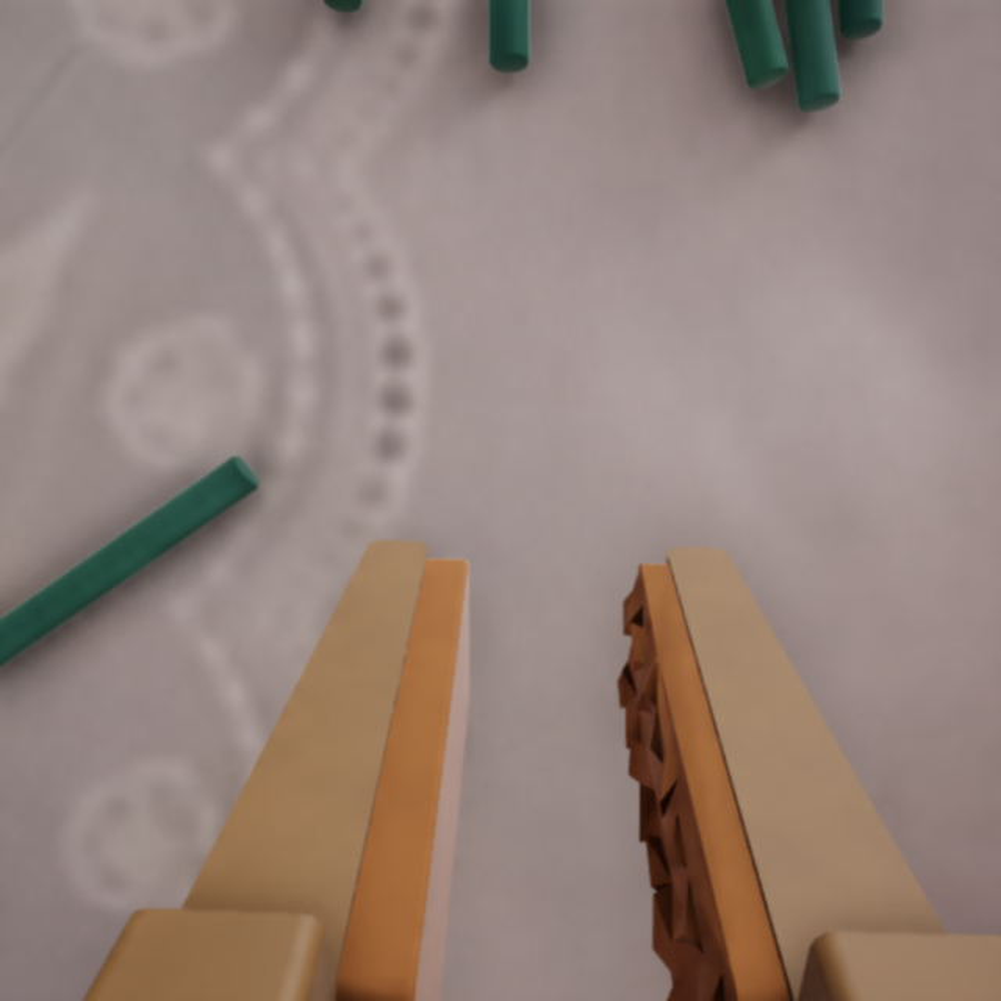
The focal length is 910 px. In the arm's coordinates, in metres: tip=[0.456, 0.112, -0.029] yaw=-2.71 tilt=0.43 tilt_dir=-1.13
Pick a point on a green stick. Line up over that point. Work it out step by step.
Green stick: at (516, 14)
Where the gripper would land: (536, 571)
Error right in the image ≈ -0.004 m
Error up in the image ≈ 0.066 m
Image right, in the arm's axes = (cos(yaw), sin(yaw)) = (cos(-2.71), sin(-2.71)) = (-0.908, -0.418)
Image up, in the arm's axes = (-sin(yaw), cos(yaw)) = (0.418, -0.908)
Move = error right · image right + error up · image up = -0.004 · (-0.908, -0.418) + 0.066 · (0.418, -0.908) = (0.031, -0.058) m
New position = tip + move = (0.456, 0.112) + (0.031, -0.058) = (0.487, 0.054) m
Length of the move = √(0.031² + (-0.058)²) = 0.066 m
Lined up already (within 0.02 m)? 0.066 ≥ 0.02, so no
